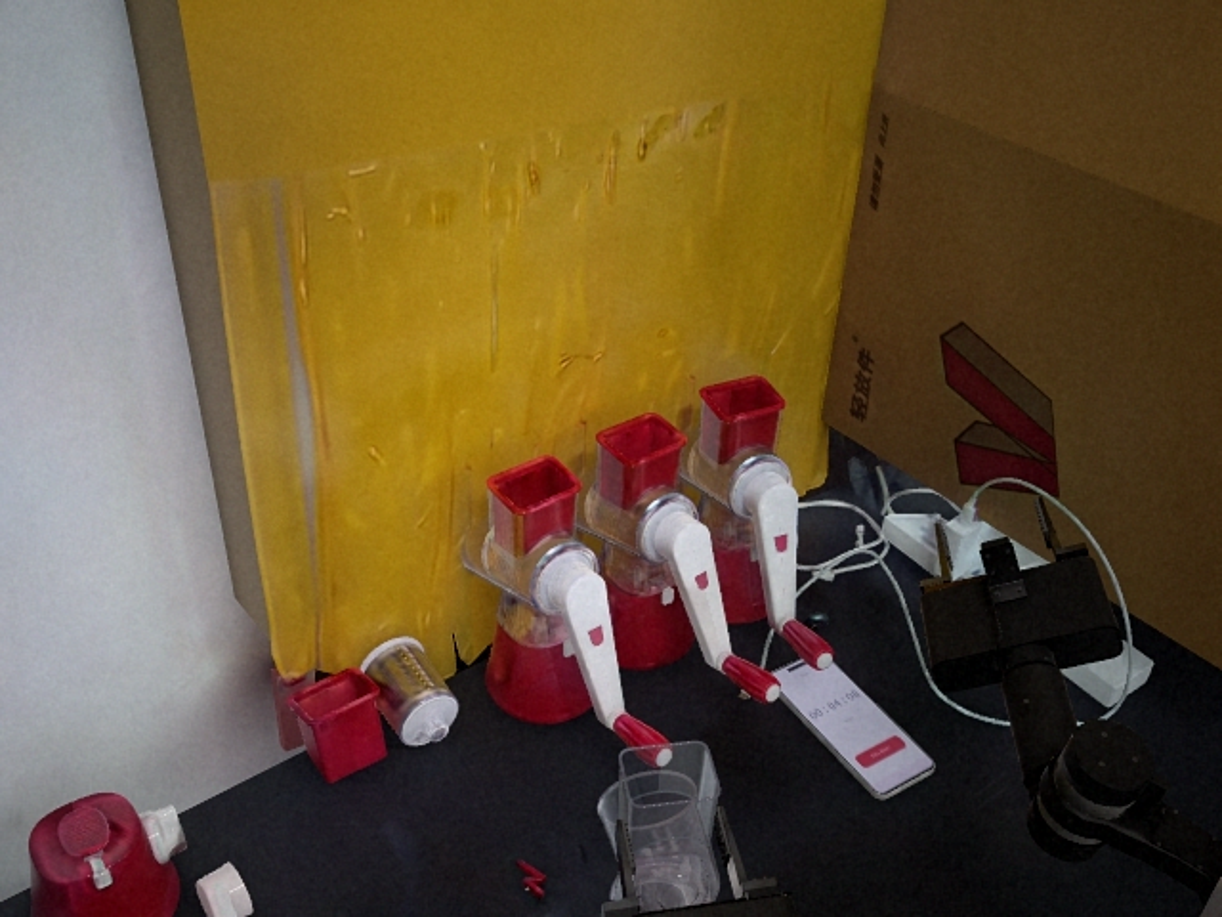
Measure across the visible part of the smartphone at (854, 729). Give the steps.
Real size: about 16.8 cm
Edges: (788, 663), (910, 785)
Size in the image = sqrt((910 - 788)^2 + (785 - 663)^2) = 173 px
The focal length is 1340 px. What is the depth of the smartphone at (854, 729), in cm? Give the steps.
Depth = focal length * real size / size in the image = 1340 * 16.8 / 173 = 130.1 cm
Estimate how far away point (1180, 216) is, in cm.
105.4
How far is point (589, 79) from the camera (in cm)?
104.0
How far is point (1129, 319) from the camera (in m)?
1.13
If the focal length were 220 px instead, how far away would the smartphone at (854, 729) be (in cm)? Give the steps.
Depth = focal length * real size / size in the image = 220 * 16.8 / 173 = 21.4 cm
